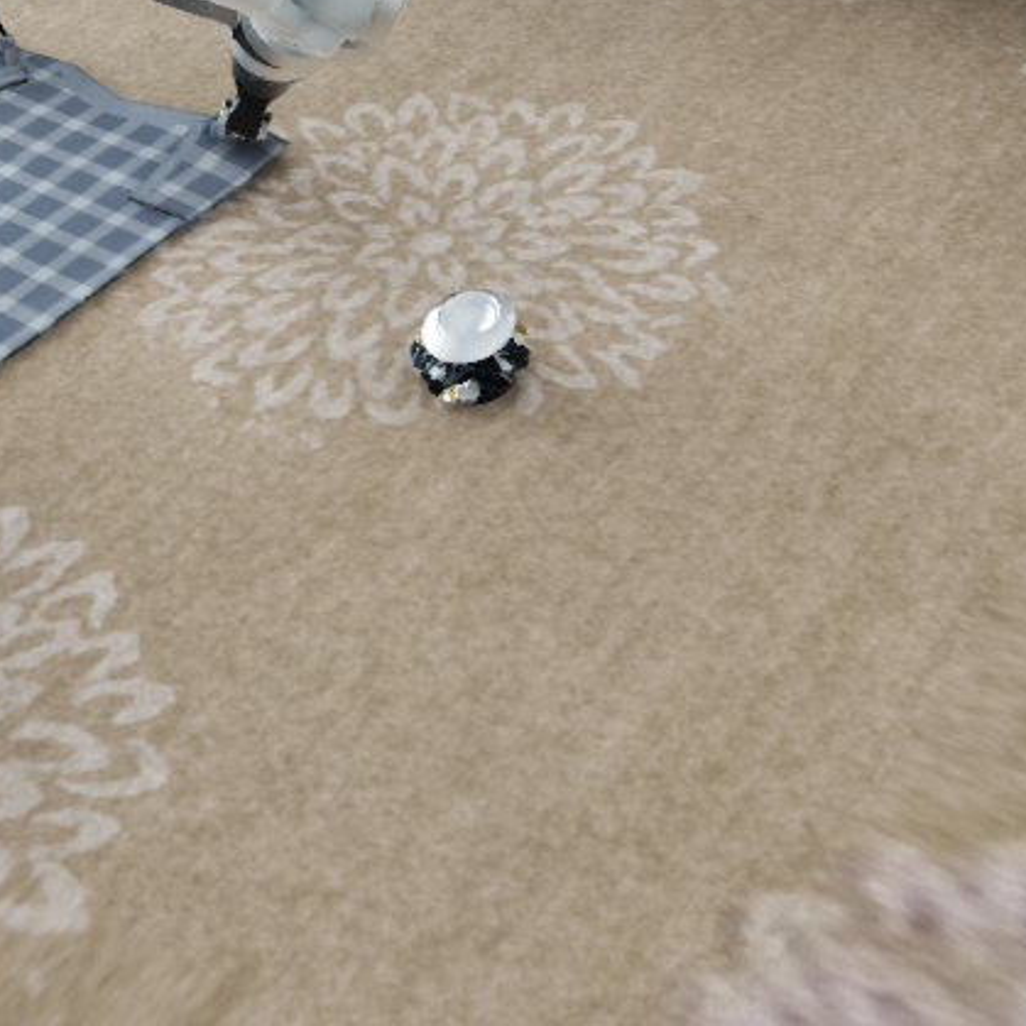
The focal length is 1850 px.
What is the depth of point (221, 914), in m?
0.929
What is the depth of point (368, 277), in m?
1.337
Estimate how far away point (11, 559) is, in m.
1.132
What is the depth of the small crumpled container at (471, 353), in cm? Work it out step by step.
Real size: about 8.0 cm
Opposite edges: (428, 390), (512, 306)
Apparent size = sqrt((512 - 428)^2 + (390 - 306)^2) = 119 px
Distance from the camera = focal length * real size / apparent size = 1850 * 8.0 / 119 = 124.4 cm
